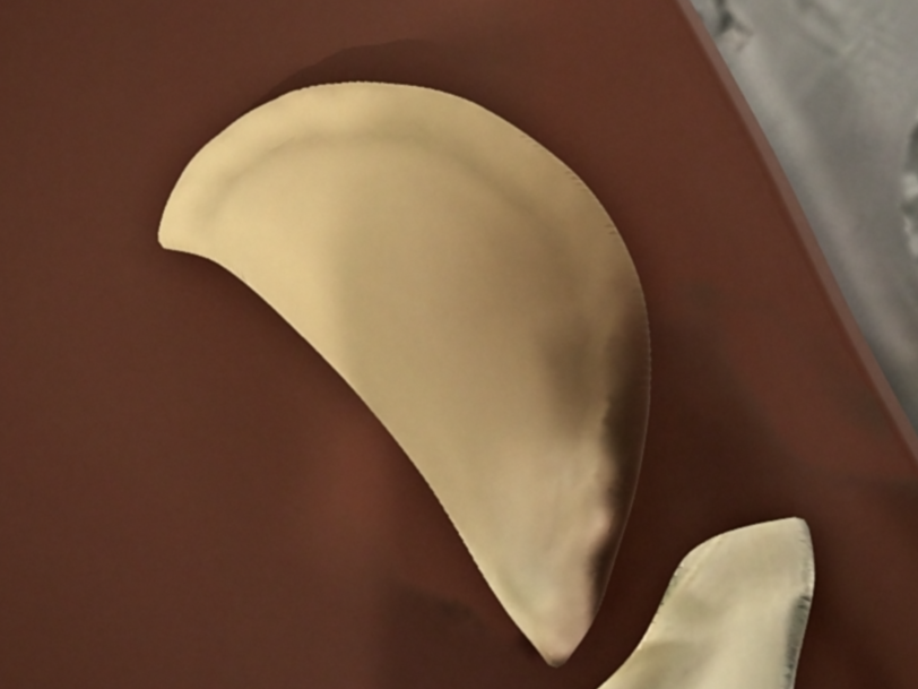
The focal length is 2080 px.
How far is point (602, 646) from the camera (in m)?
0.30
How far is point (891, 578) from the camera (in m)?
0.29
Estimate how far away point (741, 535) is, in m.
0.29
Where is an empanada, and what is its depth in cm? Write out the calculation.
Pixel: (423, 187)
Edges: (374, 414), (600, 204)
Apparent size = sqrt((600 - 374)**2 + (414 - 204)**2) = 309 px
True size ~ 4.5 cm
Distance from the camera = focal length * true size / apparent size = 2080 * 4.5 / 309 = 30.3 cm
